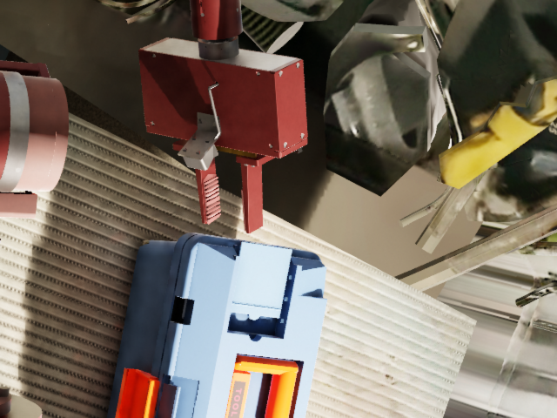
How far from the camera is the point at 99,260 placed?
2.015 metres

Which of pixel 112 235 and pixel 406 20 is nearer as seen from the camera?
pixel 112 235

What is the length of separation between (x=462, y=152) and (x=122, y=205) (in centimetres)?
47.5

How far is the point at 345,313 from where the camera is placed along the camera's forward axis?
2200 millimetres

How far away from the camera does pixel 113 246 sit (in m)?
2.022

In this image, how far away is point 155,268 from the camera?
78.47 inches

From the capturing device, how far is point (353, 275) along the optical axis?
220.0cm

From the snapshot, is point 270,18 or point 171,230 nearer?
point 171,230

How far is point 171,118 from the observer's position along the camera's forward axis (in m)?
1.880

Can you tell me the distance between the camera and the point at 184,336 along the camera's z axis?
6.317ft

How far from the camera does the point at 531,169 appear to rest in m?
2.466

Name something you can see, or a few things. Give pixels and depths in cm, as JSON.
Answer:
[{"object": "dark grey scrap", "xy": [374, 141], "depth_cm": 241.4}]

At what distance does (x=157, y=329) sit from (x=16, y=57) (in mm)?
884

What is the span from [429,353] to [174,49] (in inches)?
22.84

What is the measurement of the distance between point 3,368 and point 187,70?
0.363 meters

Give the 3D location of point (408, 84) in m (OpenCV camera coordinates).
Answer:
(0.157, -0.151, 2.403)

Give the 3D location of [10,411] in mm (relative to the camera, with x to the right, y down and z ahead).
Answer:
(-196, 148, 1455)

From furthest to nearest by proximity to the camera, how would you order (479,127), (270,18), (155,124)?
(479,127) > (270,18) > (155,124)
